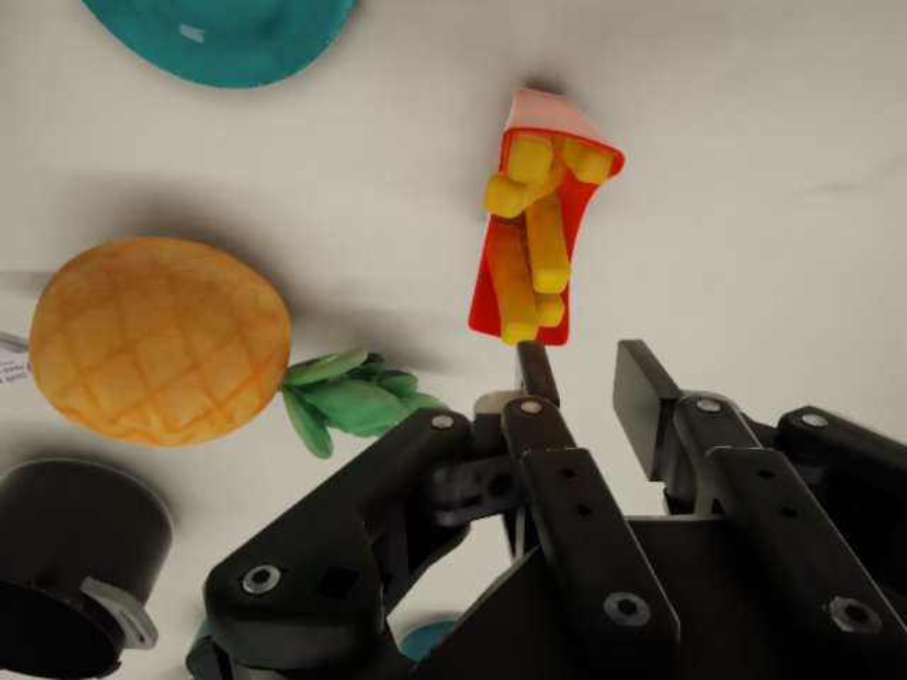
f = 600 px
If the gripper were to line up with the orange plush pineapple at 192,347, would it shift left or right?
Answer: Left
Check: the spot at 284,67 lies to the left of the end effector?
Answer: Yes
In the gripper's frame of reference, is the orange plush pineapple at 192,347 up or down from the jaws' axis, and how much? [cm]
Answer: Down by 1.4 centimeters
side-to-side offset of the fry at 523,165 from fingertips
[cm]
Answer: Left by 1.5 centimeters
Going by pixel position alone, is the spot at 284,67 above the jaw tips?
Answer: Yes
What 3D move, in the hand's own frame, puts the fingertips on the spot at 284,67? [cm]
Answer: Left by 9.6 centimeters, up by 8.1 centimeters, forward by 8.4 centimeters
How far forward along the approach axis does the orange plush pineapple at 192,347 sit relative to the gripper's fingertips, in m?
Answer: 0.050 meters
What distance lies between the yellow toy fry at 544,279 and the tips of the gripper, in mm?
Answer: 45 millimeters
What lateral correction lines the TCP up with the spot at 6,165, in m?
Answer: Left by 0.222 meters
